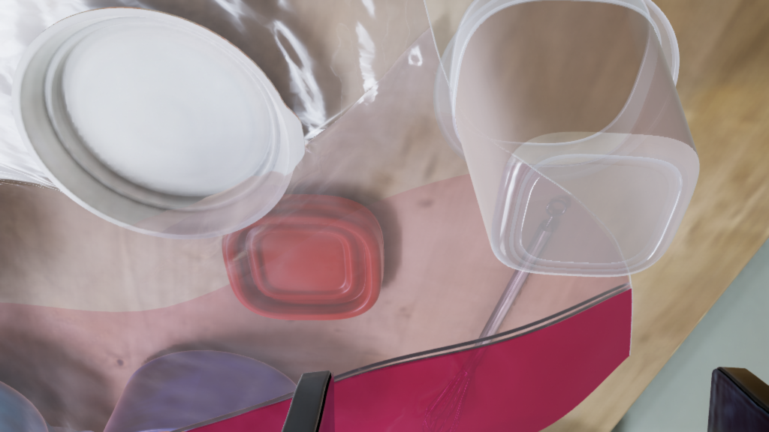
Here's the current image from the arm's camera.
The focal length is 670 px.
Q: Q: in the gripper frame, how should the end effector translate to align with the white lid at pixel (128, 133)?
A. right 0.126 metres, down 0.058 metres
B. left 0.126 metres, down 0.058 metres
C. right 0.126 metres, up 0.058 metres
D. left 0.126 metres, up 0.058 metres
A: D. left 0.126 metres, up 0.058 metres
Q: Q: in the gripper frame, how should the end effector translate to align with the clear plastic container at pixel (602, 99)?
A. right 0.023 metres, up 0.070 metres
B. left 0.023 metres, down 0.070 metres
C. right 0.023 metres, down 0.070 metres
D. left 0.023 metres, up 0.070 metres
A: A. right 0.023 metres, up 0.070 metres
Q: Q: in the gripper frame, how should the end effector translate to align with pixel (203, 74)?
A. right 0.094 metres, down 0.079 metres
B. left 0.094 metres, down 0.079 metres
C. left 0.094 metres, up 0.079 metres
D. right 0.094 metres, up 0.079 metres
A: C. left 0.094 metres, up 0.079 metres
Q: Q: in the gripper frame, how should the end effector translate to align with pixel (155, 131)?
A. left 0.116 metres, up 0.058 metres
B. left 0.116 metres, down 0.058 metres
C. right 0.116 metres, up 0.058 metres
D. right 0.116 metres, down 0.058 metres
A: A. left 0.116 metres, up 0.058 metres
